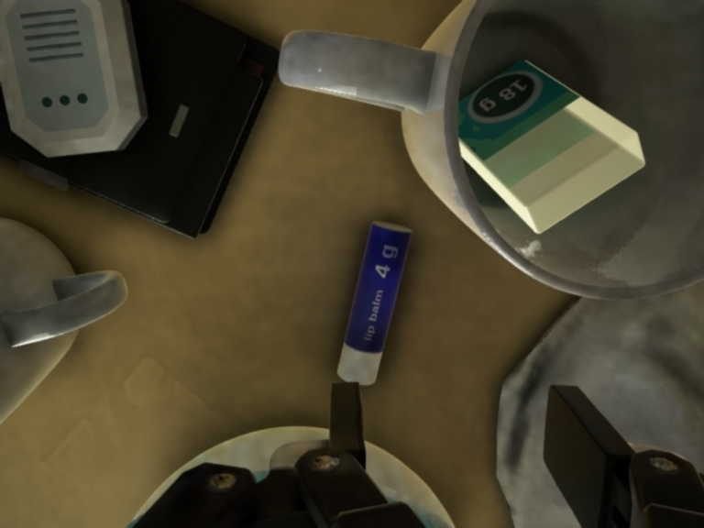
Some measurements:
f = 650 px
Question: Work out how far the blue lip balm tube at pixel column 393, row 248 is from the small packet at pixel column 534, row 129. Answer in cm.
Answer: roughly 7.1 centimetres

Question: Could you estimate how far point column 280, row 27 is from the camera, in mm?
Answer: Roughly 254 millimetres.

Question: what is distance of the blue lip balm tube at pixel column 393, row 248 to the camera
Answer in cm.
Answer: 25.8 centimetres.

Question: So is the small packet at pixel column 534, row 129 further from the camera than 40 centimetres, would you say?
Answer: No

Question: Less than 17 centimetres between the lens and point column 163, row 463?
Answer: No

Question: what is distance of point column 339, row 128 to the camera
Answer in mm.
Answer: Around 263 millimetres.

